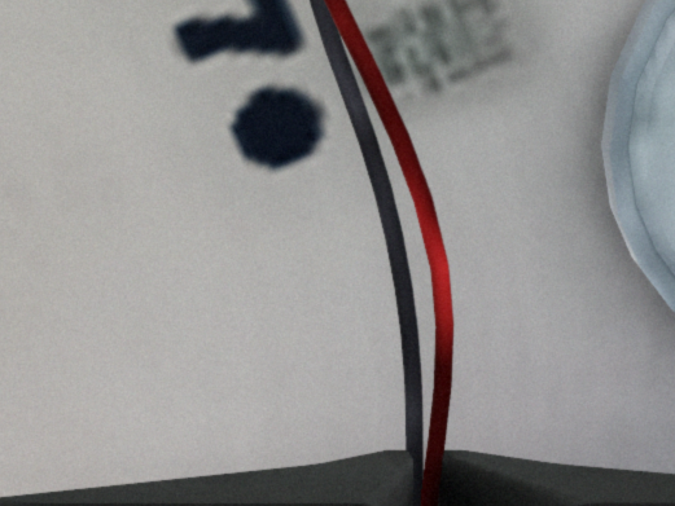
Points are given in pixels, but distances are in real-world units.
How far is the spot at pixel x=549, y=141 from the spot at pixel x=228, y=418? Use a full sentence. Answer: Measured in 3D, the distance from the spot at pixel x=549, y=141 to the spot at pixel x=228, y=418 is 5.5 cm.
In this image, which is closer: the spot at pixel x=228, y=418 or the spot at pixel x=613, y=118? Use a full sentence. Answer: Of the spot at pixel x=228, y=418 and the spot at pixel x=613, y=118, nearest the camera position is the spot at pixel x=613, y=118.
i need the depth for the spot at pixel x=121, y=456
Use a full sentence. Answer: The distance from the camera to the spot at pixel x=121, y=456 comes out to 19.6 cm.
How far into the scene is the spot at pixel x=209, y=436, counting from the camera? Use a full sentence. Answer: The distance between the lens and the spot at pixel x=209, y=436 is 19.5 cm.
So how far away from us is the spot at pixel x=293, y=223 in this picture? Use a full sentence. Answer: Along the camera's viewing axis, the spot at pixel x=293, y=223 is 18.7 cm out.
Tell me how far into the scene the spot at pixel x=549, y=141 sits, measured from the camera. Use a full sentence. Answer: The camera sees the spot at pixel x=549, y=141 at a depth of 18.4 cm.
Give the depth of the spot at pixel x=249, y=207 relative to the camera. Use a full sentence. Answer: The spot at pixel x=249, y=207 appears at a camera distance of 18.7 cm.
